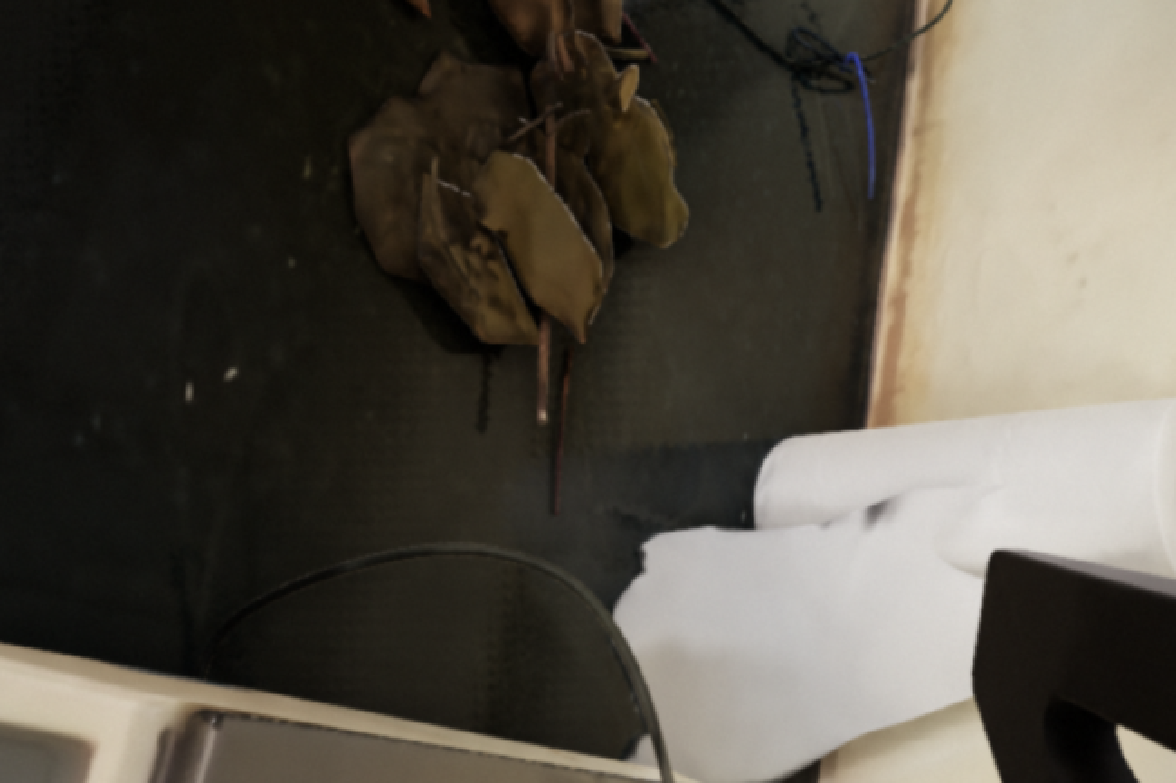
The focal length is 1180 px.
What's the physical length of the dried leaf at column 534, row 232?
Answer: 8 centimeters
